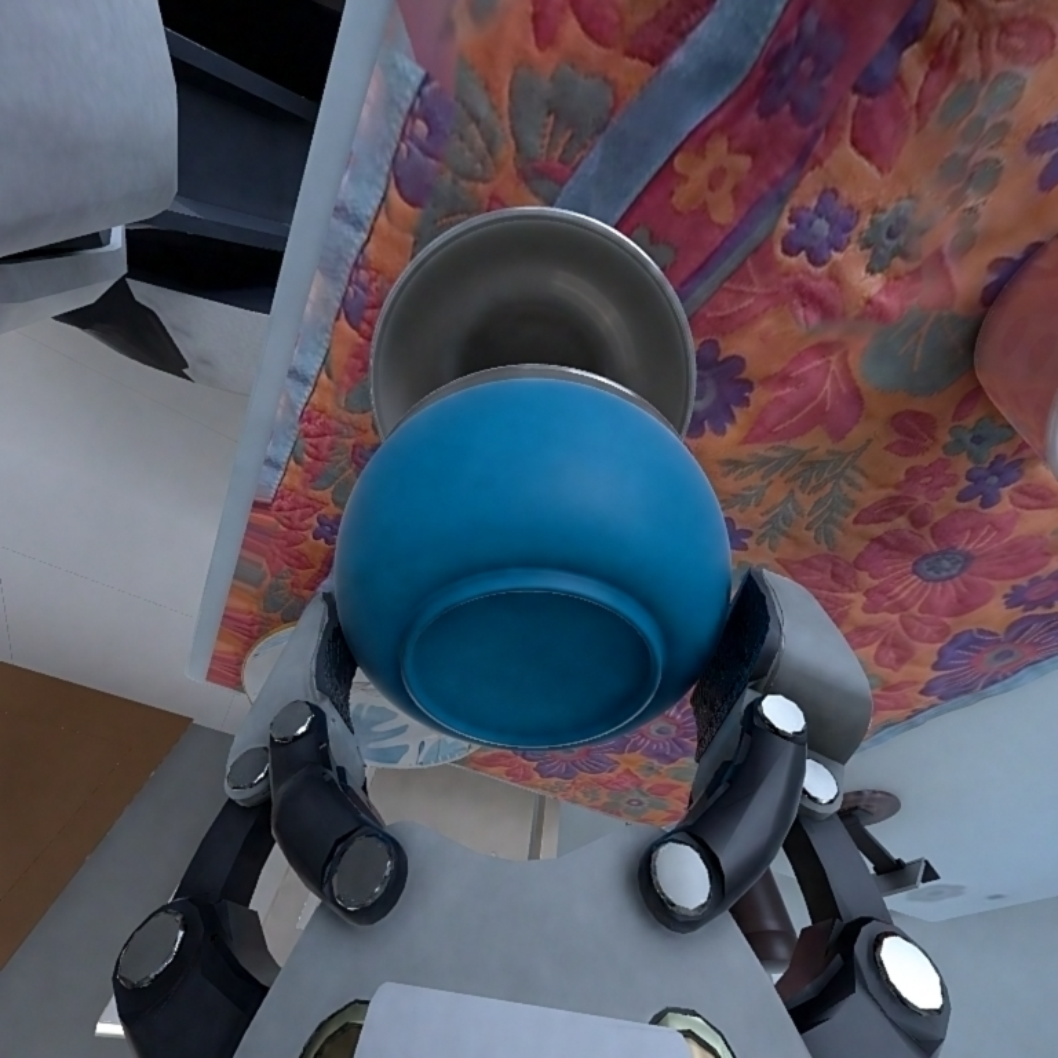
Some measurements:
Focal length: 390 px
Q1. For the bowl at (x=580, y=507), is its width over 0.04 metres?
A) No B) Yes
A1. B

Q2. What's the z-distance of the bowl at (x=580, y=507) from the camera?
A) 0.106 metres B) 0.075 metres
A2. B

